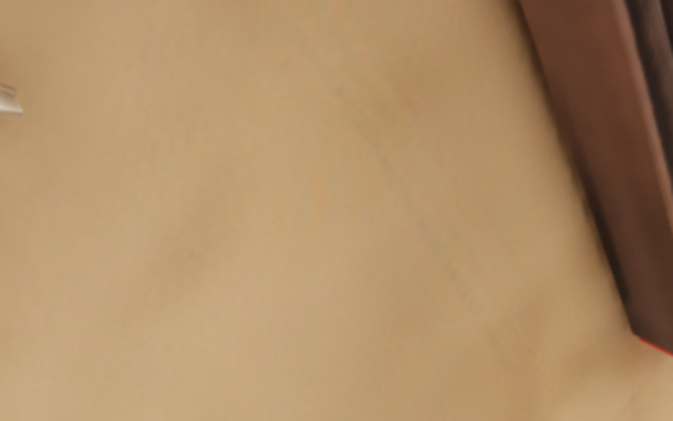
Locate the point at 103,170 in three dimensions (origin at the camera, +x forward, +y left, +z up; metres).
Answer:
(0.166, 0.027, 0.005)

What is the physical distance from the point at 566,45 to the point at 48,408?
90mm

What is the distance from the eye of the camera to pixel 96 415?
6.99 inches

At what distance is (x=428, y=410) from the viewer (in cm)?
23.1

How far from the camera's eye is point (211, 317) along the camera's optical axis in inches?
7.36

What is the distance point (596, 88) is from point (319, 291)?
5.1 cm

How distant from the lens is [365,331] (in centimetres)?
21.2

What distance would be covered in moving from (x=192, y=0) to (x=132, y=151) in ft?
0.063

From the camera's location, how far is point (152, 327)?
18.0cm

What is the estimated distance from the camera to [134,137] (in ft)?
0.551

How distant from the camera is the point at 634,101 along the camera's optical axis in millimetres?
204

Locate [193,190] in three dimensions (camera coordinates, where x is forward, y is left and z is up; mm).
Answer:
(177, 18, 2)

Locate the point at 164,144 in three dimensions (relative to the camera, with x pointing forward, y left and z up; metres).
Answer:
(0.172, 0.021, 0.008)

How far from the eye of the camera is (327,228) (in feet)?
0.650

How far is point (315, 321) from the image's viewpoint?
0.665ft

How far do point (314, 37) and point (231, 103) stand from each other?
15 mm

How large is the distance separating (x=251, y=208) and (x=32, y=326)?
0.035 metres
